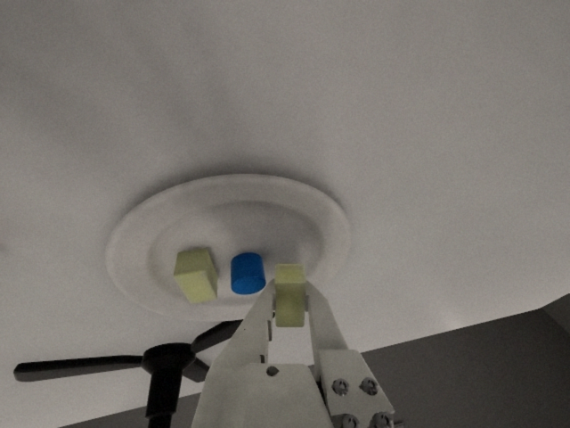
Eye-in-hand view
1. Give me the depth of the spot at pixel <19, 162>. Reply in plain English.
Looks like 9.4 centimetres.
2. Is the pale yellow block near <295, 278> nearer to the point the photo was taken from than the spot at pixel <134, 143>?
no
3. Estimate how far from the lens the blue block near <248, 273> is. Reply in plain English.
Its depth is about 15.1 centimetres.
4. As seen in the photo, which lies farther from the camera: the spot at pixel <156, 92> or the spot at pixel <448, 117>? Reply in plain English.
My answer is the spot at pixel <448, 117>.
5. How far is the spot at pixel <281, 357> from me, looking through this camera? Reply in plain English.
Maybe 39.7 centimetres.
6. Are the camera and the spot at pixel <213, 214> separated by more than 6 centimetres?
yes
